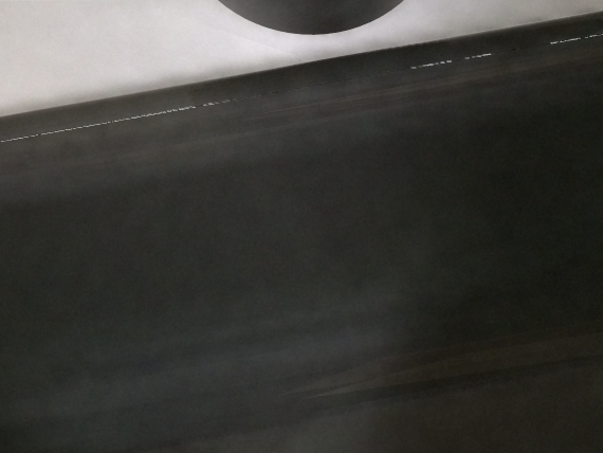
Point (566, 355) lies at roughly 8 in from the camera.
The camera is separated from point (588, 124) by 7 in.
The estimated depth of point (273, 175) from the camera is 6 in.
